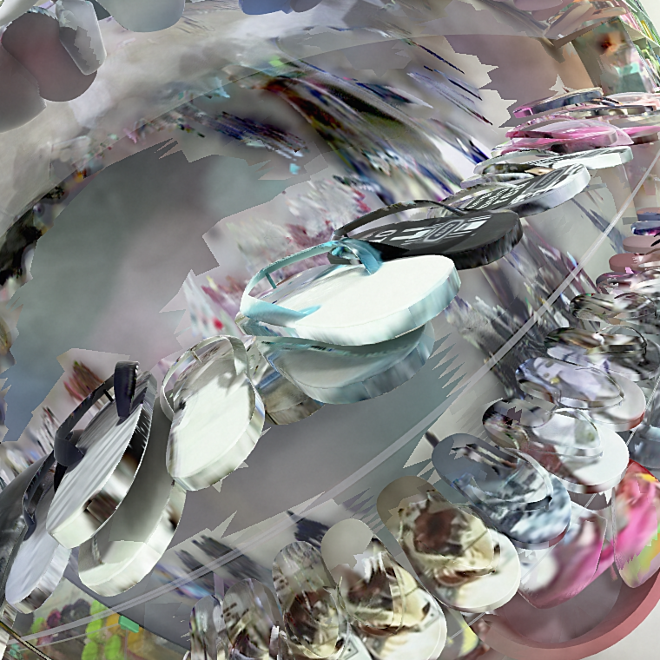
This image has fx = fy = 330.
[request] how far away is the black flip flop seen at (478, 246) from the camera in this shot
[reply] 156 mm
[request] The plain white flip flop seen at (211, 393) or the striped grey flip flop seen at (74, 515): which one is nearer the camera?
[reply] The striped grey flip flop
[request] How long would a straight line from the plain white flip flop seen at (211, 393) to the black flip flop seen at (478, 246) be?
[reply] 208 mm
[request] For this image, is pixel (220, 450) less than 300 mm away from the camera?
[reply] Yep
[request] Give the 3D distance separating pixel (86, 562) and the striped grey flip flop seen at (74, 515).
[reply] 59 mm
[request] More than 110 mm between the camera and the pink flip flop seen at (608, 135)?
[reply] Yep
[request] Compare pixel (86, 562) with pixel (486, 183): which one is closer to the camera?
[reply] Pixel (86, 562)
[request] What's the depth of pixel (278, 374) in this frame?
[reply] 230 mm
